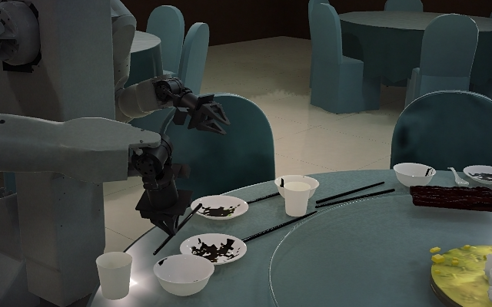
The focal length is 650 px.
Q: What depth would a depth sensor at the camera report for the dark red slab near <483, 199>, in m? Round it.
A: ~1.6 m
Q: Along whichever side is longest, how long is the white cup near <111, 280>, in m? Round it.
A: ~0.1 m
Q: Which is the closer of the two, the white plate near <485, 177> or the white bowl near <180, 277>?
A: The white bowl
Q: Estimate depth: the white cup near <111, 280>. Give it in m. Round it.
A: ~1.2 m
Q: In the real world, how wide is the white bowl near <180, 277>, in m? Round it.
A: ~0.1 m
